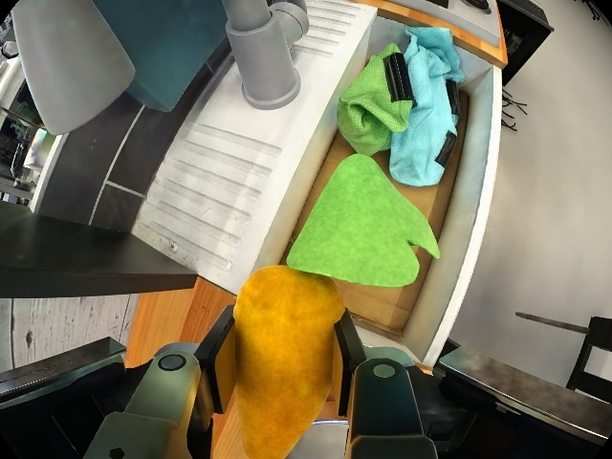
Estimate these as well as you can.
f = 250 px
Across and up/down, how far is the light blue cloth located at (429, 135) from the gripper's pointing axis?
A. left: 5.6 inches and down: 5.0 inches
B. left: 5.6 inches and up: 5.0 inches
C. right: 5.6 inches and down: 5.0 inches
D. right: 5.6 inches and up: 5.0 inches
D
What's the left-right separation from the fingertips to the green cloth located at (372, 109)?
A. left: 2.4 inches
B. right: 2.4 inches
B
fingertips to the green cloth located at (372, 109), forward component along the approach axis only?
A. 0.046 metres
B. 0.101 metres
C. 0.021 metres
B
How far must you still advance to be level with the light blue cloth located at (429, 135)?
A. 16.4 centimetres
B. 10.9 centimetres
A
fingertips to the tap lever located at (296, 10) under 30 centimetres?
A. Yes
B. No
A
